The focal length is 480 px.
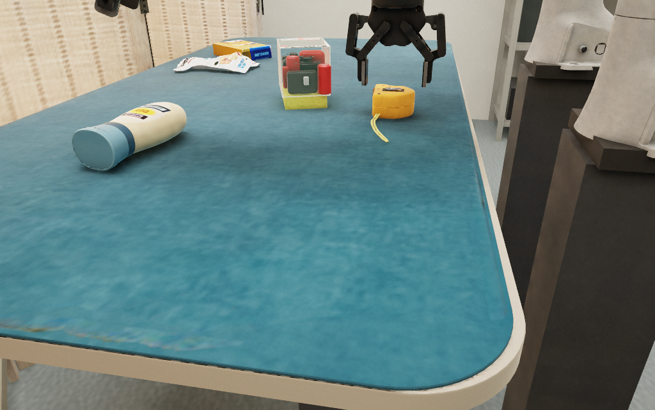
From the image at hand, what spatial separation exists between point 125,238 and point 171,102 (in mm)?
478

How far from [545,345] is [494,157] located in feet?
6.501

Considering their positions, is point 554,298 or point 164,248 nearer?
point 164,248

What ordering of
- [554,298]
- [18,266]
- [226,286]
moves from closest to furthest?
1. [226,286]
2. [18,266]
3. [554,298]

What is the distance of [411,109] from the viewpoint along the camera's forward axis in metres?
0.745

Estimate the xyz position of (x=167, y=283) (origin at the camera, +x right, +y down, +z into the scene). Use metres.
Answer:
(-0.122, 0.060, 0.367)

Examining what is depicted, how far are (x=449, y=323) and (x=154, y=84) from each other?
2.775 feet

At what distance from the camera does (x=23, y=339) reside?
319 mm

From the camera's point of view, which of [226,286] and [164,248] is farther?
[164,248]

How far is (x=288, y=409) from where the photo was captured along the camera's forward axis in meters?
1.130

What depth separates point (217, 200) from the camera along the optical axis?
49.4 cm

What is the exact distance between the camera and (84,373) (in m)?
1.238

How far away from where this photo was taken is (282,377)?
28.8 cm

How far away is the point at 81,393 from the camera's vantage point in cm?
117.9

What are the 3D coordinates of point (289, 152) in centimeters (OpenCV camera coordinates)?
(-4.9, -6.7, 61.5)

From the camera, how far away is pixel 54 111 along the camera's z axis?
0.803 m

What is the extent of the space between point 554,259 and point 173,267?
20.92 inches
